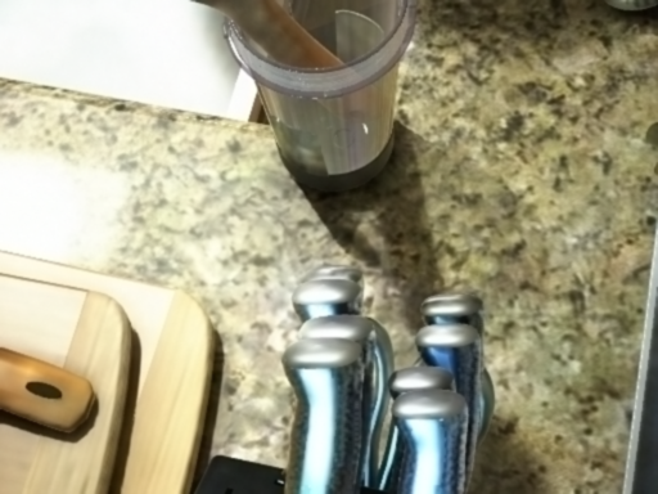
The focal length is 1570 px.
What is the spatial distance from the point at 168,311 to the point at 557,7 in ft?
1.057

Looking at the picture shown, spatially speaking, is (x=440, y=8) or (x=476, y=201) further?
(x=440, y=8)

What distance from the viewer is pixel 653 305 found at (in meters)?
0.817

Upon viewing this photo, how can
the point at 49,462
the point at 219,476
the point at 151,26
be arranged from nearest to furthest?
the point at 219,476 < the point at 49,462 < the point at 151,26

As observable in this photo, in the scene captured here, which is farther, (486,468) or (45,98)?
(45,98)

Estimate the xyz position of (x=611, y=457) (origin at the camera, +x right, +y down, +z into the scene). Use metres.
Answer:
(0.158, 0.118, 0.881)

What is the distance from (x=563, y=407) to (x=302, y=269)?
175 millimetres

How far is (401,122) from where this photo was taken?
0.984m

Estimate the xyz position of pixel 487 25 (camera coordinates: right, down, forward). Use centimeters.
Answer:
(10.2, -14.3, 101.2)

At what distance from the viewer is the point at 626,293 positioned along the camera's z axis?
3.030 ft

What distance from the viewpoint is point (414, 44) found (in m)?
1.009

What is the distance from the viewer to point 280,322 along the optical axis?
93.1 centimetres

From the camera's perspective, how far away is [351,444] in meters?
0.585

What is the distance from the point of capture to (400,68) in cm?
100.3

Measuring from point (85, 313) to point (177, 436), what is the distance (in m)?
0.090

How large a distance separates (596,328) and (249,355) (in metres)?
0.203

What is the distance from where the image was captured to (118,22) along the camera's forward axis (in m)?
1.185
